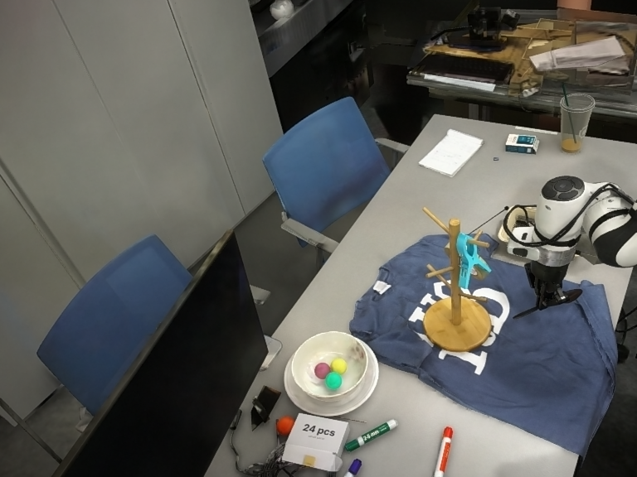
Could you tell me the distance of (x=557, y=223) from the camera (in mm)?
1093

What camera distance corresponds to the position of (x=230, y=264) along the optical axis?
3.414 ft

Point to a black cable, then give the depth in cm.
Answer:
[275,457], 125.6 cm

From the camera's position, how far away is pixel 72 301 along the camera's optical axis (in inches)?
60.42

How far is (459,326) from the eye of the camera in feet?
4.629

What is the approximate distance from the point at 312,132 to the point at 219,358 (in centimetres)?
112.3

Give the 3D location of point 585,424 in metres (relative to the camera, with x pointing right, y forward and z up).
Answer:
(0.553, 1.192, -0.385)

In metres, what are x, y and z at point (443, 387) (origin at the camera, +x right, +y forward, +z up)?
(0.284, 1.311, -0.341)

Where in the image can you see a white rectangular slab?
[457, 144]

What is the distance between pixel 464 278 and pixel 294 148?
92.3 centimetres

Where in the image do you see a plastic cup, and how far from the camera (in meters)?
(572, 132), 1.774 meters

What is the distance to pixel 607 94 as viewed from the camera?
2026 mm

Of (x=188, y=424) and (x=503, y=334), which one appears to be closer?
(x=188, y=424)

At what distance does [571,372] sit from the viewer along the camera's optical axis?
128.2 centimetres

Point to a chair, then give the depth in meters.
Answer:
(307,160), 2.009 meters

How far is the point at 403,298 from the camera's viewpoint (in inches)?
59.68

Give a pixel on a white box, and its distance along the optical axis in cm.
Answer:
[309, 444], 123.9 cm

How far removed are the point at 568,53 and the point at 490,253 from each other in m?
0.991

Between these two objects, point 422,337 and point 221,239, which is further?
point 422,337

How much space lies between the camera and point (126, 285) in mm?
1648

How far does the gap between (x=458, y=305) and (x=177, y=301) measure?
715 millimetres

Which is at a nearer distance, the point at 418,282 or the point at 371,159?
the point at 418,282

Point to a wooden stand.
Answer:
[454, 315]
